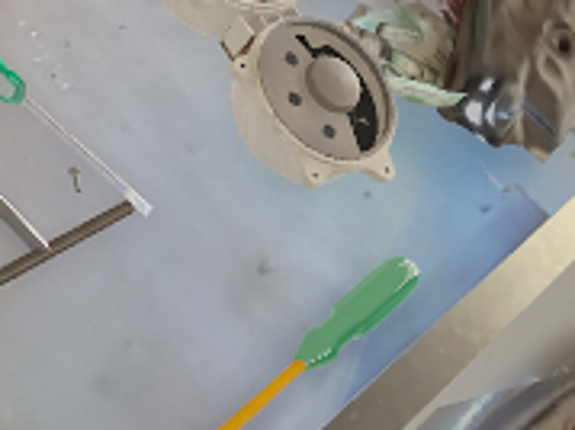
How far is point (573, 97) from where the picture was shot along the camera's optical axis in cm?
62.7

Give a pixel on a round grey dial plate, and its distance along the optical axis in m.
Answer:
(313, 117), 0.518 m

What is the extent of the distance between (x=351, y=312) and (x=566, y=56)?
235mm

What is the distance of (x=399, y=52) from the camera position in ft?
2.087

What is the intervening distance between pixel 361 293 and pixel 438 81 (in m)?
0.199

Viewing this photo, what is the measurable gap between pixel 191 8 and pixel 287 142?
0.326ft

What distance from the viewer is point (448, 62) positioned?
668 millimetres

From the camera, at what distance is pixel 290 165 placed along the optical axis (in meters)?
0.521

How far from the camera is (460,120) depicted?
646 mm

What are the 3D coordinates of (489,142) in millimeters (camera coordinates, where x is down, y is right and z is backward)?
(-45, 127, -654)

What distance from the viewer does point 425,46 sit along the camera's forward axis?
66.5cm

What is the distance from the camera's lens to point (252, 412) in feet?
1.468

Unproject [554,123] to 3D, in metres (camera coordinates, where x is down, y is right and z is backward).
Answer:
(-0.053, 0.157, -0.622)

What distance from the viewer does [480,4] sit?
2.044 ft
